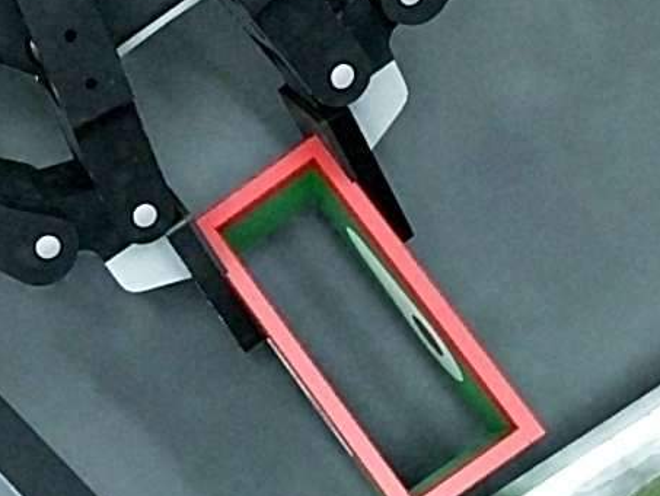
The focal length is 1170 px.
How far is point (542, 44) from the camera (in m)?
0.288
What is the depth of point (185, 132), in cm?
29.6
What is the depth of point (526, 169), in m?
0.285
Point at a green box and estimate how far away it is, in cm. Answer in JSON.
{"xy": [366, 231], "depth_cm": 23.5}
